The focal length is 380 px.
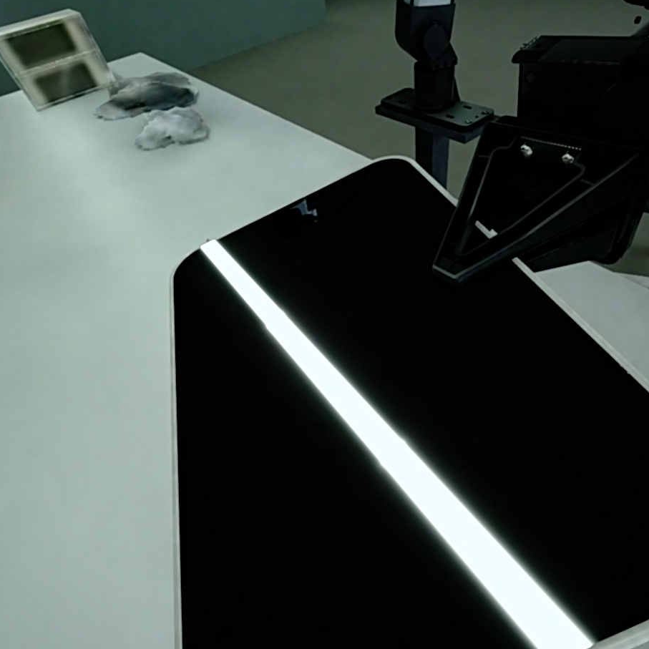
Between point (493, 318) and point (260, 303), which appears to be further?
point (260, 303)

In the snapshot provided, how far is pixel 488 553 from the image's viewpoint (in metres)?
0.101

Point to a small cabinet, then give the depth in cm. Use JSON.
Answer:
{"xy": [37, 51], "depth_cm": 105.5}

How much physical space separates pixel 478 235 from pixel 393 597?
0.463 ft

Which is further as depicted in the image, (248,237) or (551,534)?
(248,237)

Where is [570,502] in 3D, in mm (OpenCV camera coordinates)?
(67, 48, 101)

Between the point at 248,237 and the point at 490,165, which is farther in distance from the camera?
the point at 248,237

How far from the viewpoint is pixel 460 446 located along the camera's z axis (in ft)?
0.391

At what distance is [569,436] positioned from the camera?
110mm

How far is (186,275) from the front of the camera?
22.8 cm

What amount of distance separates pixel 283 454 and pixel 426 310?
0.079m

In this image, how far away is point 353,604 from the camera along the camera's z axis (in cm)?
10.6

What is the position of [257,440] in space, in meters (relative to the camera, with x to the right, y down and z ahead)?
(-0.026, 0.044, 0.146)

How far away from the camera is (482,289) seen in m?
0.150

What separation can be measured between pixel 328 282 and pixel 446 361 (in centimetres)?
7.1

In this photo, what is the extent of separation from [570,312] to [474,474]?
0.068 metres

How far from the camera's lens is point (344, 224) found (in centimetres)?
20.5

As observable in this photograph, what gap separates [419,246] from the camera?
0.176m
